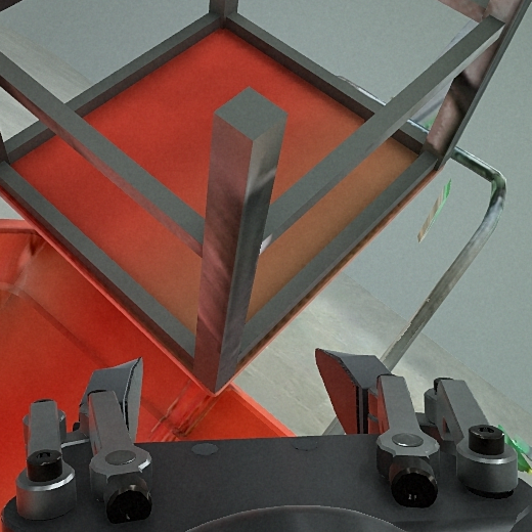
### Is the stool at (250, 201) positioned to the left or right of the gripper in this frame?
Right

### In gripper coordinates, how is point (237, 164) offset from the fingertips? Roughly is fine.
1 cm to the right, 6 cm up, 11 cm forward

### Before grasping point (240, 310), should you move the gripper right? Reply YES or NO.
YES

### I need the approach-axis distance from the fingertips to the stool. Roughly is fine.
Roughly 14 cm

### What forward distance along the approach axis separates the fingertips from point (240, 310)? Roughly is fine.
Roughly 25 cm

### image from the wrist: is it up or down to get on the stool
Up

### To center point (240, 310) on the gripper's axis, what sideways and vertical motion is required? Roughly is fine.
2 cm to the right, 4 cm down

